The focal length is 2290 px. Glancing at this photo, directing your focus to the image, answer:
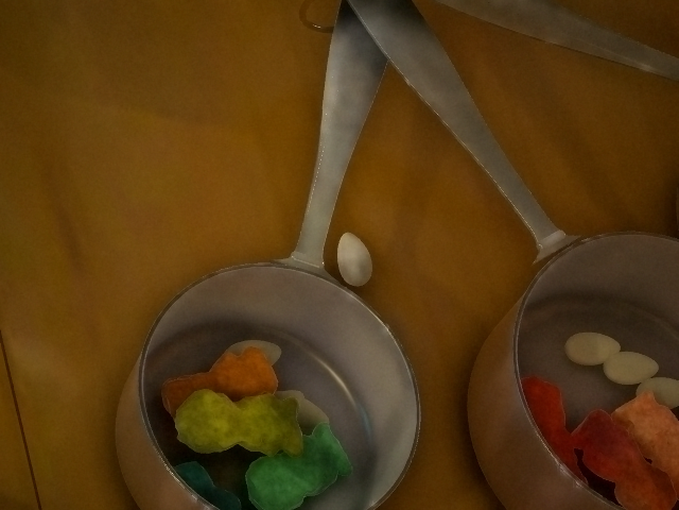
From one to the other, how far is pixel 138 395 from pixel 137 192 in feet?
0.231

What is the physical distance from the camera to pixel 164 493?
18.38 inches

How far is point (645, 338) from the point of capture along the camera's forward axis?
540 millimetres

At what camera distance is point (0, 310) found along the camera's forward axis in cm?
49.6

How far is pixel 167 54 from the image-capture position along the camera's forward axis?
53.8cm

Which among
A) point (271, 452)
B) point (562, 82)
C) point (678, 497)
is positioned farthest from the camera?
point (562, 82)

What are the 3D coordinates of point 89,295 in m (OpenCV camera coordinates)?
(-0.055, 0.009, 0.504)

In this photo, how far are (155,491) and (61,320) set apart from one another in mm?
51

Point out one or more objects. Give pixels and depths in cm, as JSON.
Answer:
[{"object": "metal measuring cup", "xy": [603, 39], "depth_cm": 52.2}, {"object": "red crumpled chunk", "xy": [621, 461], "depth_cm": 51.2}, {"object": "loose pumpkin seed", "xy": [354, 272], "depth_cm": 52.2}, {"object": "yellow sweet", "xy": [265, 421], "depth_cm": 48.6}]

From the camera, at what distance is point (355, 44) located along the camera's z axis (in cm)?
51.7

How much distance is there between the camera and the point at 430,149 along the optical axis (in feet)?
1.800

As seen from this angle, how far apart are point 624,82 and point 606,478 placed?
0.112 metres

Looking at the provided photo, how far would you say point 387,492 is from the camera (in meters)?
0.470

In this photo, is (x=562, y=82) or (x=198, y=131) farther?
(x=562, y=82)

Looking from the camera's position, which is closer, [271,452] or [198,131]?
[271,452]

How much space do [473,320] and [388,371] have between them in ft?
0.146

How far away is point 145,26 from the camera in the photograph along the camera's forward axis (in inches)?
21.26

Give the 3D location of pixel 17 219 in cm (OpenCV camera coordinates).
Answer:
(-7.1, -0.8, 50.7)
